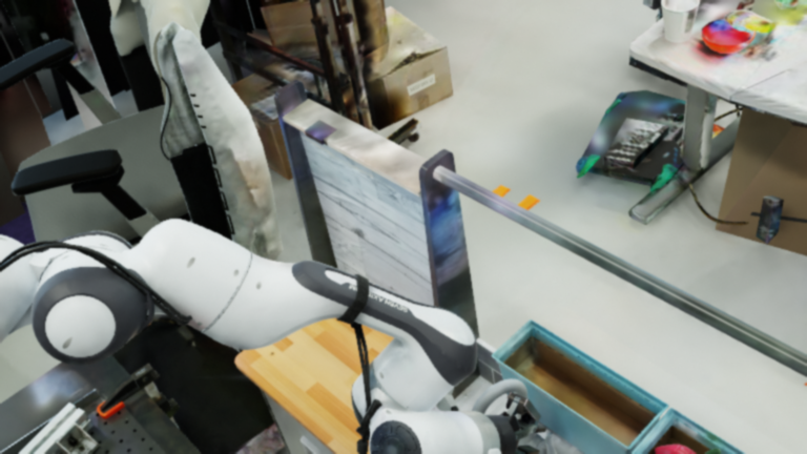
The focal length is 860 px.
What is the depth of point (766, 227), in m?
2.404
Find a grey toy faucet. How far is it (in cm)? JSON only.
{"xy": [489, 393], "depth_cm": 125.8}
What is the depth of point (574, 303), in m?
2.385
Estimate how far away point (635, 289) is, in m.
2.388
